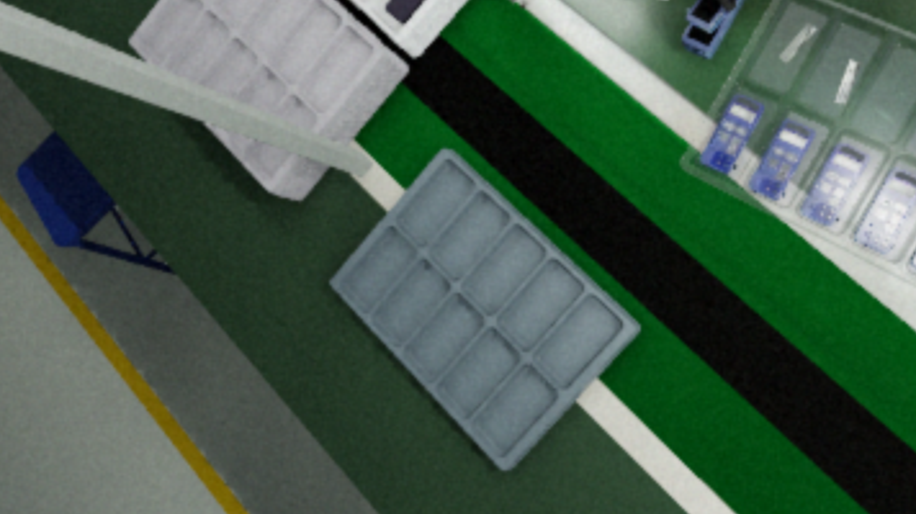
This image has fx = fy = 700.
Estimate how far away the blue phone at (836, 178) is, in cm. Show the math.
Real span ≈ 12.9 cm
Endpoints: (815, 220), (853, 147)
Apparent span = sqrt((853 - 815)^2 + (220 - 147)^2) = 82 px
Depth = focal length * real span / apparent span = 700 * 12.9 / 82 = 110.1 cm
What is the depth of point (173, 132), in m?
1.475
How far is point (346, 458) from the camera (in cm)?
129.9
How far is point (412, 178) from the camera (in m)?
1.315
